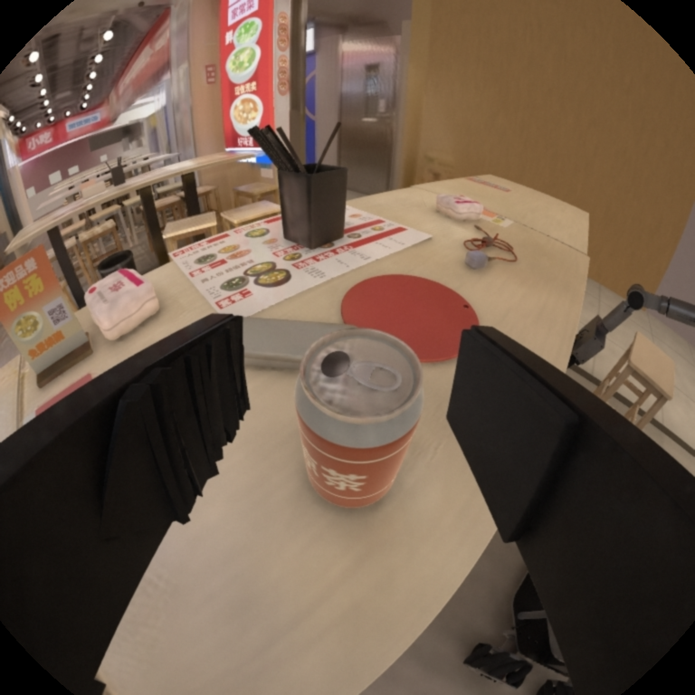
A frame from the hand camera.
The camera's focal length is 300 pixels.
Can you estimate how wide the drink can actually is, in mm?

57 millimetres.

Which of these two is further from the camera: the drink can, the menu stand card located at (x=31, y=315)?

The menu stand card.

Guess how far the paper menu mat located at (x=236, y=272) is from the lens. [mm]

434 millimetres.

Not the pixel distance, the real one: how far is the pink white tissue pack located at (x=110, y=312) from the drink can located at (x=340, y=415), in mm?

343 millimetres.

